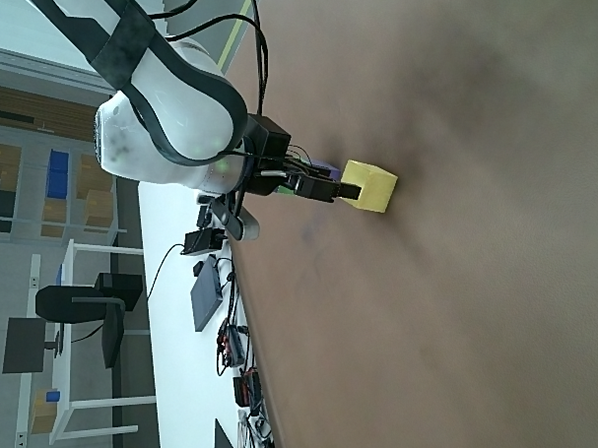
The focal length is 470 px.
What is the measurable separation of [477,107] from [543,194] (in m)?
0.15

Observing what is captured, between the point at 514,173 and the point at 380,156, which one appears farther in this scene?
the point at 380,156

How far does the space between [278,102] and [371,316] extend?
1.887 ft

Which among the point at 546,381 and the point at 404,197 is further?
the point at 404,197

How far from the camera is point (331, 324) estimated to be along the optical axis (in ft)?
2.77

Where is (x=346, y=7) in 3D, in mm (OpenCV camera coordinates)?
(91, -421, 911)

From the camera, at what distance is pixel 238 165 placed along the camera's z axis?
1.940ft

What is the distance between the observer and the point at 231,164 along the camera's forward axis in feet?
1.92

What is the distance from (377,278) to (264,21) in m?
0.80

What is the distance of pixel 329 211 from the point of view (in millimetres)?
884

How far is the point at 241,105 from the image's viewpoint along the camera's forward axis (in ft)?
1.52

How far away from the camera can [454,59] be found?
0.68 meters

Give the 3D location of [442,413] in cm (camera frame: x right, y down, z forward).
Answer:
(18.6, 24.6, 63.0)

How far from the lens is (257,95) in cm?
119.9

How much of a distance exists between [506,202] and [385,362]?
299mm

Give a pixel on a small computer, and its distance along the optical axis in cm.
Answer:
(209, 284), 130.9 cm

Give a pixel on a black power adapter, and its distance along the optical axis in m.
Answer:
(200,246), 1.343 m

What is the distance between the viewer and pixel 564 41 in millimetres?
547

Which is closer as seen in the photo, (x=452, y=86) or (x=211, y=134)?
(x=211, y=134)
